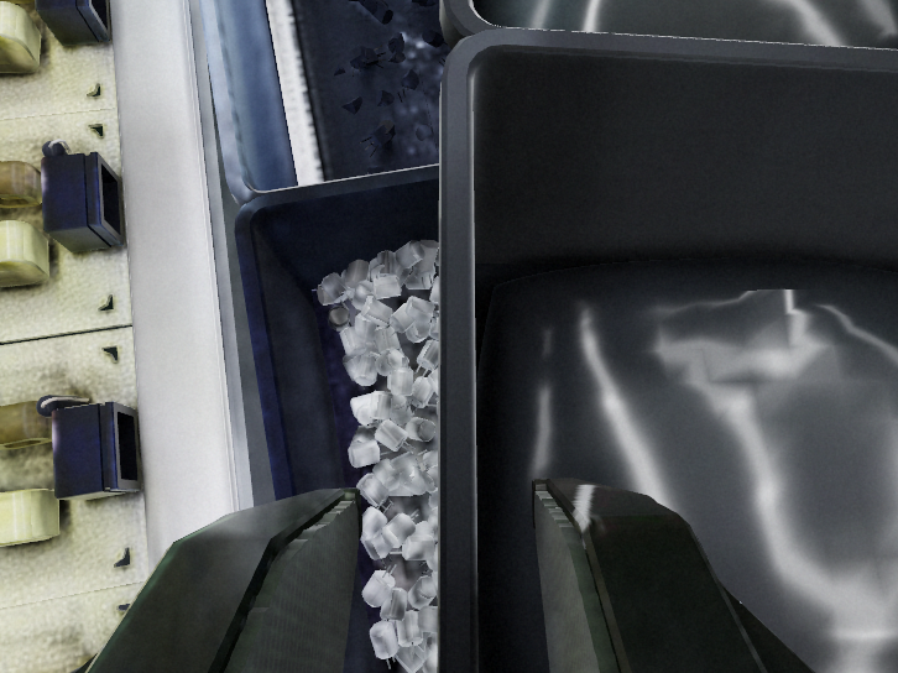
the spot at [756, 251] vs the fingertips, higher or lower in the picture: higher
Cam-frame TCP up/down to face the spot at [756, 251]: up
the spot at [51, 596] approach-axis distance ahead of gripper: 7.6 cm
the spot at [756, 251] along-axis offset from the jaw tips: 6.0 cm
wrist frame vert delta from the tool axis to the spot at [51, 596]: down: 6.9 cm
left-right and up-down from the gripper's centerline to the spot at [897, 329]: right: 7.3 cm, up: 0.9 cm
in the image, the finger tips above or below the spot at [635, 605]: above
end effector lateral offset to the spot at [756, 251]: right: 5.5 cm
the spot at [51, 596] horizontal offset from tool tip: left: 10.0 cm
